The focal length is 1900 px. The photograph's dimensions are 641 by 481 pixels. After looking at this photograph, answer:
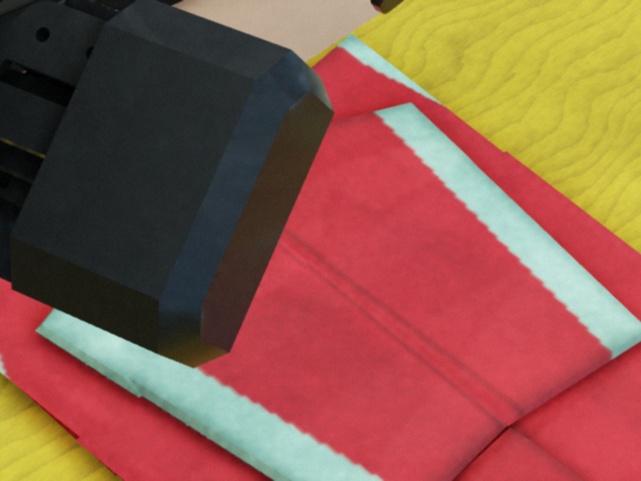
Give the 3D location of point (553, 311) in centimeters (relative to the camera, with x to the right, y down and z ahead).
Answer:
(6.4, 1.9, 52.3)

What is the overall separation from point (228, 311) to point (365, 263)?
0.17 metres

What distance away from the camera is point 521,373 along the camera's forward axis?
1.655ft

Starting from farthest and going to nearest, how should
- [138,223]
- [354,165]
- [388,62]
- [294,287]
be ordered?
[388,62] > [354,165] > [294,287] > [138,223]

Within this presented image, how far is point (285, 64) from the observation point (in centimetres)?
35.2

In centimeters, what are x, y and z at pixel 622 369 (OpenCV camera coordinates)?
(8.2, 3.5, 51.8)

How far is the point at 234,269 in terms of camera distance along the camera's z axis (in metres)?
0.35

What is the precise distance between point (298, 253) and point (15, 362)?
8.6cm

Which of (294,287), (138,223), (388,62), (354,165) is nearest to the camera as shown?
(138,223)

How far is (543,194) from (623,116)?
0.200 ft

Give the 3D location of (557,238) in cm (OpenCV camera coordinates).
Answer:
(6.8, -0.1, 55.1)

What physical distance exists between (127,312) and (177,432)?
134 mm

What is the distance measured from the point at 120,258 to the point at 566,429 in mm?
189

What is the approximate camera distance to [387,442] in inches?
18.90

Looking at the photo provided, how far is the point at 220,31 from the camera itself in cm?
35.7

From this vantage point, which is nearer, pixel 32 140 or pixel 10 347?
pixel 32 140

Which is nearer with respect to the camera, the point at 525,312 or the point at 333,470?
the point at 333,470

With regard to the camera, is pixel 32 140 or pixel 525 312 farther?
pixel 525 312

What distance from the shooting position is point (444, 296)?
520 millimetres

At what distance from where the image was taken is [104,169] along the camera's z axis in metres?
0.35

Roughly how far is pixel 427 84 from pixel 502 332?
0.387 ft

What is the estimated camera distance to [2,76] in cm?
38.2

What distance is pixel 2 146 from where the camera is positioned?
0.38 m
